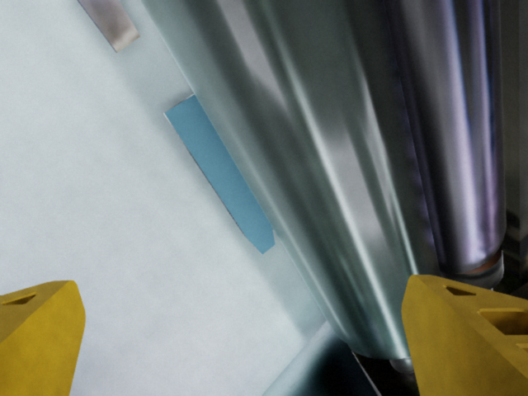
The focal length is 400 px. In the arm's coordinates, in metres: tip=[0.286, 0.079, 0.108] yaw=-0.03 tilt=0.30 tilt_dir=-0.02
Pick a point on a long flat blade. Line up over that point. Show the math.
Long flat blade: pixel (109, 26)
Where the gripper would land: (179, 132)
Offset right in the picture ≈ -0.022 m
Offset up in the picture ≈ 0.045 m
Picture right, in the arm's axes = (cos(yaw), sin(yaw)) = (cos(-0.03), sin(-0.03)) = (1.000, -0.030)
Picture up, in the arm's axes = (-sin(yaw), cos(yaw)) = (0.030, 1.000)
Move = offset right × picture right + offset up × picture up = -0.022 × (1.000, -0.030) + 0.045 × (0.030, 1.000) = (-0.021, 0.046) m
New position = tip + move = (0.286, 0.079) + (-0.021, 0.046) = (0.265, 0.125) m
Distance to move = √((-0.021)² + 0.046²) = 0.051 m
Lined up before moving (within 0.02 m)? 0.051 ≥ 0.02, so no
